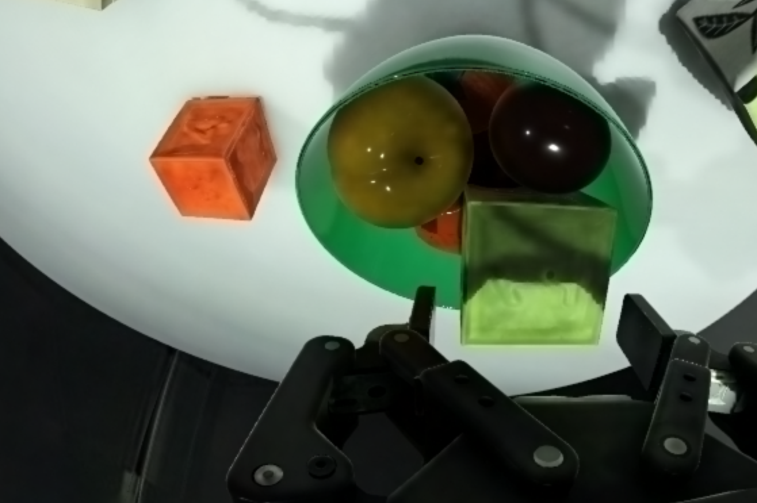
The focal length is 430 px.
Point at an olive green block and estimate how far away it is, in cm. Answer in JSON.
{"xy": [532, 240], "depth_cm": 14.6}
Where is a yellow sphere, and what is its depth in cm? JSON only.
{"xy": [393, 152], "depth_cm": 14.0}
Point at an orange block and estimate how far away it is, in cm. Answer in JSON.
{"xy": [211, 173], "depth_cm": 21.0}
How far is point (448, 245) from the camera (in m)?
0.214
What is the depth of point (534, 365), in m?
0.537
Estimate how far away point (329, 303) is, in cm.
44.7
